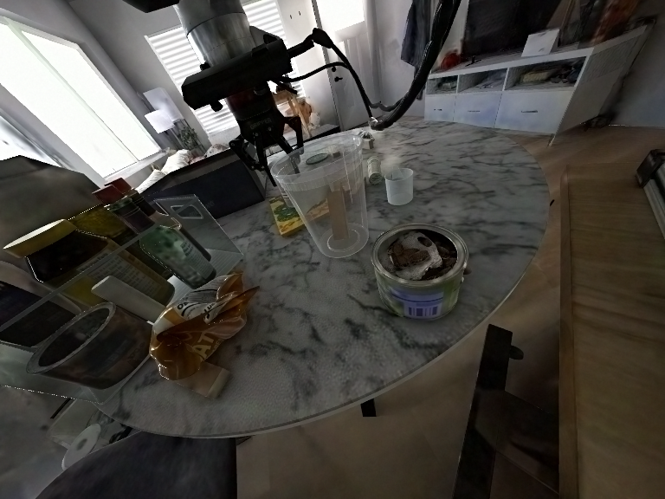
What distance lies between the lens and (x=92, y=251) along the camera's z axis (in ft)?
0.804

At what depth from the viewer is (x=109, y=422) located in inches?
34.96

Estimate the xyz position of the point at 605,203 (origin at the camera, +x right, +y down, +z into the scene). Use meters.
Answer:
(0.376, -0.064, 0.267)

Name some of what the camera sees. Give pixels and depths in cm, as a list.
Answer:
- orange snack bag (176, 327): 17.6 cm
- round container (393, 293): 18.2 cm
- translucent large tub (310, 175): 19.5 cm

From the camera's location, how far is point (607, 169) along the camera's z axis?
1.020ft

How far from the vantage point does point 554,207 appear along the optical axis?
1.176m

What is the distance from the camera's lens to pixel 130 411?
21.3 centimetres

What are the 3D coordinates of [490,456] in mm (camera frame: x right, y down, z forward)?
(426, 556, 522)

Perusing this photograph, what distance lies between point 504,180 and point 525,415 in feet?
2.269

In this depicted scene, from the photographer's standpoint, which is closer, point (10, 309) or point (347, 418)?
point (10, 309)

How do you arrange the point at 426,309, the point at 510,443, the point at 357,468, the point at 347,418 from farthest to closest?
1. the point at 347,418
2. the point at 357,468
3. the point at 510,443
4. the point at 426,309

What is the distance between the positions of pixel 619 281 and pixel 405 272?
8.73 inches

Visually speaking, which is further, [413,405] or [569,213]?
[413,405]

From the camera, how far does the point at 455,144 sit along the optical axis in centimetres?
46.9

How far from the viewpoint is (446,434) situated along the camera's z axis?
63.7 centimetres

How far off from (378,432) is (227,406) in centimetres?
74.9

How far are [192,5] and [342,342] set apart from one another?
42.7 cm

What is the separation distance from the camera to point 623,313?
179 mm
